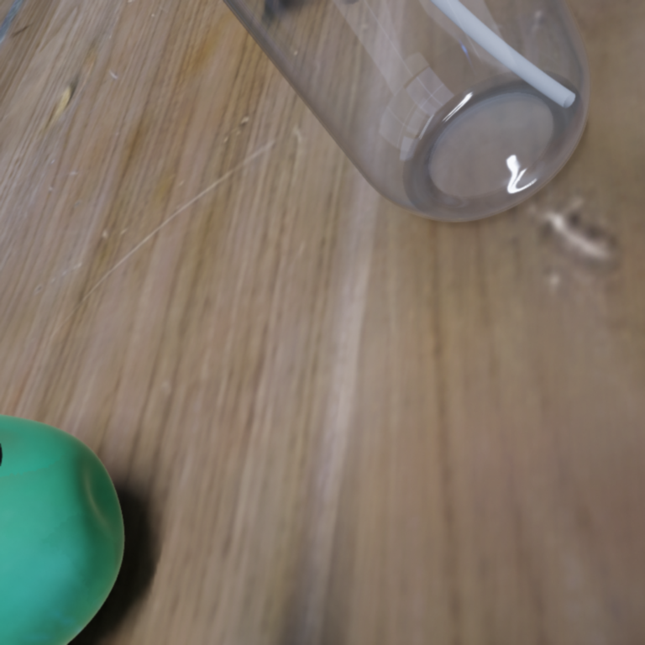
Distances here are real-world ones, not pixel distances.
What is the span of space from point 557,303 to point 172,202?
0.17m

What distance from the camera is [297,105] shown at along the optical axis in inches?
10.61

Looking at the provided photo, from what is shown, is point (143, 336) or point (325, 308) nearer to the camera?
point (325, 308)

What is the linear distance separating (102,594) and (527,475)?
4.12 inches

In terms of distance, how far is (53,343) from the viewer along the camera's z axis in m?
0.28

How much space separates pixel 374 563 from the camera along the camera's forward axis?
0.16 metres

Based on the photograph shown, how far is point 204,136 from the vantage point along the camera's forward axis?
0.975ft

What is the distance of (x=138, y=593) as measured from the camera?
191 millimetres

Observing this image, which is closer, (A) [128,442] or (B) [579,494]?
(B) [579,494]

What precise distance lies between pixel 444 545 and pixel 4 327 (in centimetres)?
22.7

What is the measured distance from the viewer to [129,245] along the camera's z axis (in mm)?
286

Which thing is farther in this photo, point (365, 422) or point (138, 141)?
point (138, 141)

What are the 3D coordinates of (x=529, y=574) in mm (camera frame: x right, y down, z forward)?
(38, 47, 138)

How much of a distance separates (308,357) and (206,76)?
0.18 metres

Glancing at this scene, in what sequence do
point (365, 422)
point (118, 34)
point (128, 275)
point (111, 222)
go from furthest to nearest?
point (118, 34)
point (111, 222)
point (128, 275)
point (365, 422)

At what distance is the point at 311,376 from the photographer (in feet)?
0.64

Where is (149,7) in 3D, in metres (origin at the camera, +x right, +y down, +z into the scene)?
(-0.095, -0.173, 0.410)

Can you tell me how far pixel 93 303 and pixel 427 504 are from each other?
0.17 m

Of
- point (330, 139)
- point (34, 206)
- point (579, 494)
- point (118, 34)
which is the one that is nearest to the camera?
point (579, 494)

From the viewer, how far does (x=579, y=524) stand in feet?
0.45

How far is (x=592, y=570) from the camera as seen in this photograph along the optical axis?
13.3 cm

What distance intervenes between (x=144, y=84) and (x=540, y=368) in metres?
0.27

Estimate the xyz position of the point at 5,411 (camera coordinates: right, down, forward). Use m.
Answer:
(-0.116, 0.033, 0.274)
